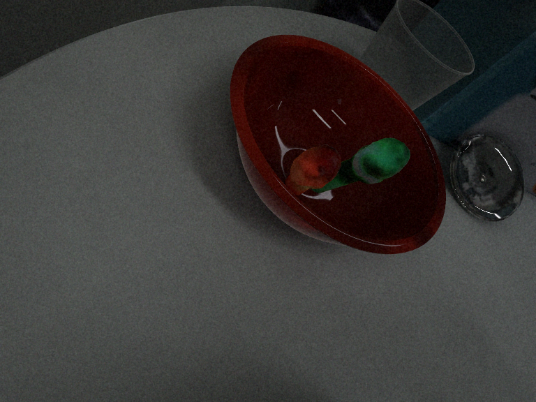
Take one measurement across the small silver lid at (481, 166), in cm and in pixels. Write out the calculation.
Actual size ≈ 9.2 cm
Endpoints: (467, 138), (507, 217)
Apparent size = √((507 − 467)² + (217 − 138)²) = 89 px
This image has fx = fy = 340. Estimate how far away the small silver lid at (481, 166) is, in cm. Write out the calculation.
Depth = focal length × actual size ÷ apparent size = 340 × 9.2 ÷ 89 = 35.1 cm
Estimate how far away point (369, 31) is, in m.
0.43
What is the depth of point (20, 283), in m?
0.15
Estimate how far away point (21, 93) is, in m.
0.19
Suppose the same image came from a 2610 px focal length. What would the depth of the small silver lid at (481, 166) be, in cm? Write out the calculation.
Depth = focal length × actual size ÷ apparent size = 2610 × 9.2 ÷ 89 = 269.8 cm
